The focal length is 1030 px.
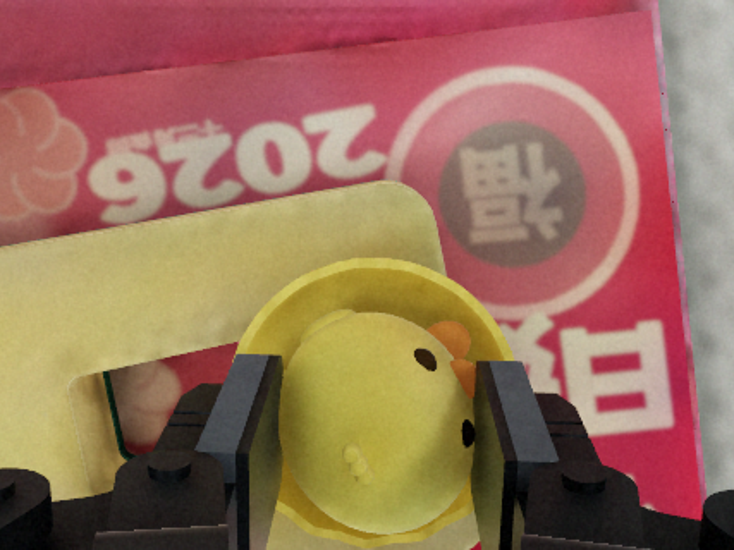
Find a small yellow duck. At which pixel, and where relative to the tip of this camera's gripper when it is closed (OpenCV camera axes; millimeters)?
(389, 439), offset (2, -1, -10)

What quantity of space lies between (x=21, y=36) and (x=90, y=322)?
2.62 inches

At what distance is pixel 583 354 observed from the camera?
8.31 inches

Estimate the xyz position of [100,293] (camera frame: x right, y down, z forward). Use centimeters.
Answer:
(-4.7, 0.3, 18.2)

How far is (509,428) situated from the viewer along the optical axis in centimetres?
13.2

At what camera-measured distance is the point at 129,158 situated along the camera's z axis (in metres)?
0.208

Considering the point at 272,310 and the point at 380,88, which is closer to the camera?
the point at 272,310

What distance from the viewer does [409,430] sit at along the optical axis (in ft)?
0.481

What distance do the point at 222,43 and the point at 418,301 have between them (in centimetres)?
7.2

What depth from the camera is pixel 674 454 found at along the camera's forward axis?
0.700ft

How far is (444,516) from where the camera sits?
170 millimetres

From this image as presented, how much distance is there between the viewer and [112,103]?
206mm

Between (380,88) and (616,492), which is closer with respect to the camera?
(616,492)

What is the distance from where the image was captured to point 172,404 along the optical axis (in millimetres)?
213

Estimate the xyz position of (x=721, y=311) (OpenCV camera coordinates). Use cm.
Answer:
(7.7, 0.8, 22.3)

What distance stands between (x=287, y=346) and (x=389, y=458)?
0.132 ft

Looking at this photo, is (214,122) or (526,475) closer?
(526,475)
